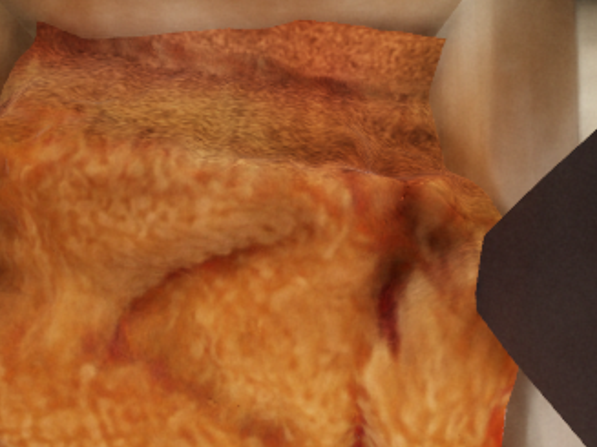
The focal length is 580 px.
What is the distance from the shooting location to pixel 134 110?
113 mm

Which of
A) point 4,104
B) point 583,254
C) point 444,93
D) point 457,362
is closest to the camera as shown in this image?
point 583,254

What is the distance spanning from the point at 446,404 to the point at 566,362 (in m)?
0.027

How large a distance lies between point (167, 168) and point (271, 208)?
0.018 m

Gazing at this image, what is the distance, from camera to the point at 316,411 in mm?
97

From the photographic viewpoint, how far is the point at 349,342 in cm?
9.5

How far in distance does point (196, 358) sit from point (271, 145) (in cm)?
4.2

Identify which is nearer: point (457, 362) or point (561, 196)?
point (561, 196)

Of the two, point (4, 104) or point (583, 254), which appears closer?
point (583, 254)

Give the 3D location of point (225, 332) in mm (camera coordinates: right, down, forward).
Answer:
(-13, 19, 101)

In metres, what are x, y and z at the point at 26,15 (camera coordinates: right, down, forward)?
(-0.064, -0.049, 0.130)

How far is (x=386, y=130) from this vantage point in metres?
0.138

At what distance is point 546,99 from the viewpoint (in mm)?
90

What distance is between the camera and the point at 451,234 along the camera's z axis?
0.102 meters

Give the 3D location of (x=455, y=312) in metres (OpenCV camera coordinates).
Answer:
(0.024, 0.014, 0.089)

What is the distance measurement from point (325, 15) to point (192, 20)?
3.1 cm

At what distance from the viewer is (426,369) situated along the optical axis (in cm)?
8.8

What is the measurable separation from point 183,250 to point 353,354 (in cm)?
3.3

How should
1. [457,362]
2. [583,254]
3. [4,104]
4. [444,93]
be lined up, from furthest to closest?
1. [444,93]
2. [4,104]
3. [457,362]
4. [583,254]

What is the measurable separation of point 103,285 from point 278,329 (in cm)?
3.1

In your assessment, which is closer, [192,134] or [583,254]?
[583,254]

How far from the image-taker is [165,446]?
0.319 feet

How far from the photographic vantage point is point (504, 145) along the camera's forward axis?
0.342ft
